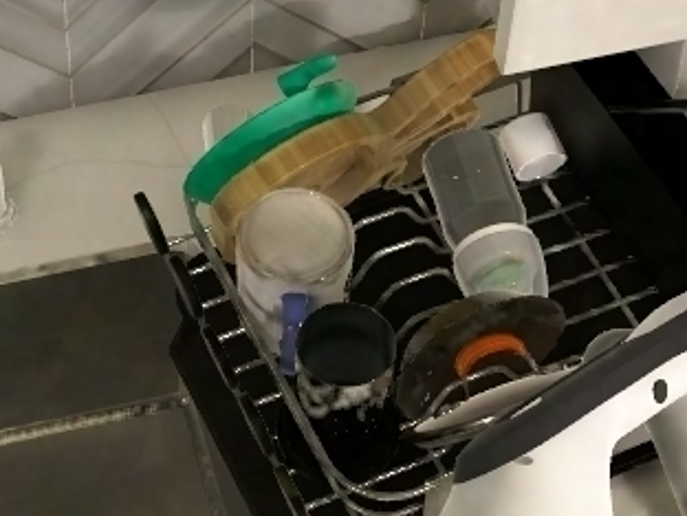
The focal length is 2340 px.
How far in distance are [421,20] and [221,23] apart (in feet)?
0.58

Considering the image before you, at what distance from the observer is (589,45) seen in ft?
4.72

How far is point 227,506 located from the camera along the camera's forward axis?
1.91m

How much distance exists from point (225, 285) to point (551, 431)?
580 millimetres

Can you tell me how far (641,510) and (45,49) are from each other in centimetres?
57.5

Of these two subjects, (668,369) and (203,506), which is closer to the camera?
(668,369)

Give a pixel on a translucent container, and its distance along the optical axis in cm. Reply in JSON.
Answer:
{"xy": [487, 263], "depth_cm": 166.8}

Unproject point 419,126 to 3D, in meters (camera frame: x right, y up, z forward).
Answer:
(0.054, 0.093, 1.663)

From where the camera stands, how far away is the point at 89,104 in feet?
6.17

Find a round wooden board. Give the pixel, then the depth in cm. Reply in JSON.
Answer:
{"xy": [267, 146], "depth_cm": 161.1}

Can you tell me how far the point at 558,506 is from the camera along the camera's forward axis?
1095 mm

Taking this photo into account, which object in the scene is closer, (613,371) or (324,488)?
(613,371)

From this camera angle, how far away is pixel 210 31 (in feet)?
6.08

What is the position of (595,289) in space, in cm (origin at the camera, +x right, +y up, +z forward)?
(19.2, -2.4, 179.6)

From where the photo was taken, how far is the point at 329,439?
161.9cm

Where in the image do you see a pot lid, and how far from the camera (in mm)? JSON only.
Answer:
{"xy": [474, 422], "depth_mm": 1542}

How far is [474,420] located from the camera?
1.54 m

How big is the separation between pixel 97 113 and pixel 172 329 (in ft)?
0.62

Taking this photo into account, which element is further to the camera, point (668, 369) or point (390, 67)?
point (390, 67)

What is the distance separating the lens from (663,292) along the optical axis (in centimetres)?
172.4

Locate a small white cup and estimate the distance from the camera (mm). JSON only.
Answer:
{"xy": [527, 146], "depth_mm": 1759}
